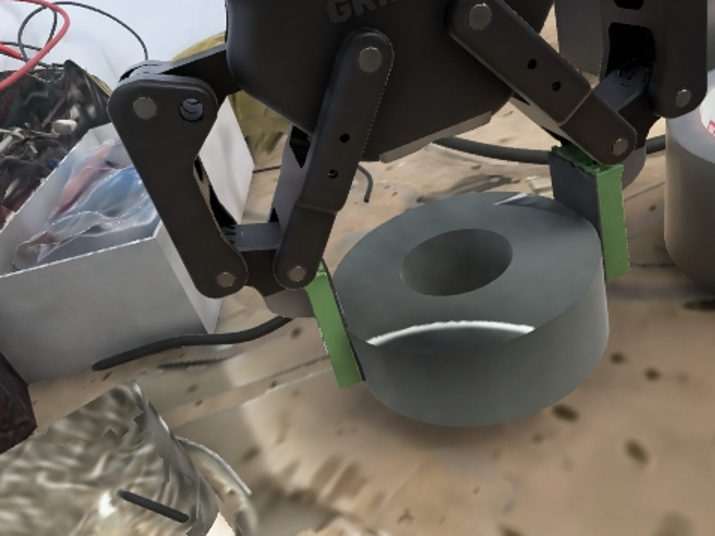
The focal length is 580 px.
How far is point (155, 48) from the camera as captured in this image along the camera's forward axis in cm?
55.2

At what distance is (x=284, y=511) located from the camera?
0.179 metres

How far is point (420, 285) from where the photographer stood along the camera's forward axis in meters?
0.199

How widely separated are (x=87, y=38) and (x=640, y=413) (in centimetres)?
51.9

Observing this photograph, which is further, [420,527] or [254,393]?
[254,393]

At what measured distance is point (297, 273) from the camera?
0.506 ft

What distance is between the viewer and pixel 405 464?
7.12 inches

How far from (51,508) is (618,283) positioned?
0.705 feet

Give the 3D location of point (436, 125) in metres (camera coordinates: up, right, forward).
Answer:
(0.036, 0.020, 0.147)

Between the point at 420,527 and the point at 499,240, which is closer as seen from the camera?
the point at 420,527

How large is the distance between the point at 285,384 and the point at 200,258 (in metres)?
0.091

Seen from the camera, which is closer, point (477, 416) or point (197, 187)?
point (197, 187)

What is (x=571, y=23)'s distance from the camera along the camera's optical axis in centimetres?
35.9

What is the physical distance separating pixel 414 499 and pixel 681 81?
13.3cm

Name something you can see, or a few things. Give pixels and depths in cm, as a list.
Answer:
- dark grey tape roll (510, 322): 15.1 cm

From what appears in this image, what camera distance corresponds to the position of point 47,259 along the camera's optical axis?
25.3 centimetres

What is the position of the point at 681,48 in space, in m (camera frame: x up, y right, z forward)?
(0.055, 0.080, 0.152)

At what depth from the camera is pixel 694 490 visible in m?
0.154
